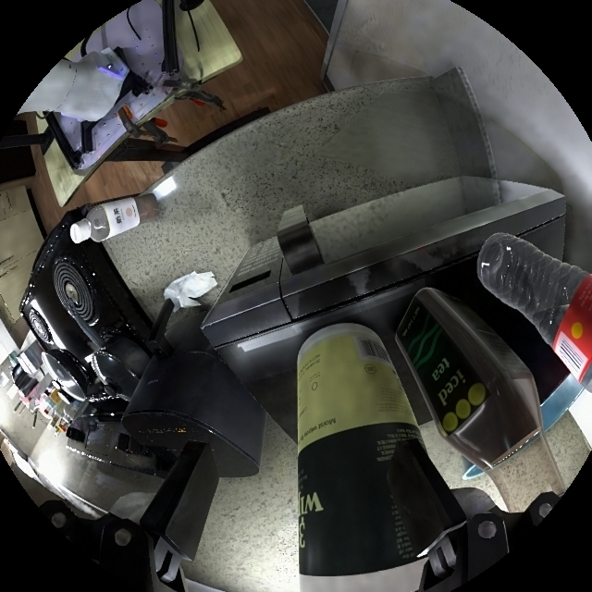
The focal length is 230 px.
Q1. I need the actual distance from the crumpled white sheet at (188, 287) to the brown tea bottle at (444, 364), not the on-screen one. In inches, please.
A1. Close to 19.5 in.

Q2. Find the real distance, not the image one, between pixel (288, 49) and the clear bottle at (524, 273). In inches, please.
A2. Looks like 59.6 in.

Q3. Distance from pixel (220, 320) to pixel (353, 451)? In inches, please.
A3. roughly 6.2 in

Q4. Pixel (288, 49) or the clear bottle at (524, 273), farther from camera?
A4. Pixel (288, 49) is deeper.

Q5. Estimate the camera's range to the brown tea bottle at (444, 364). In inches, please.
A5. Roughly 4.9 in from the viewpoint.

Q6. The crumpled white sheet at (188, 287) or pixel (125, 162), farther from camera?
A6. Farther: pixel (125, 162)

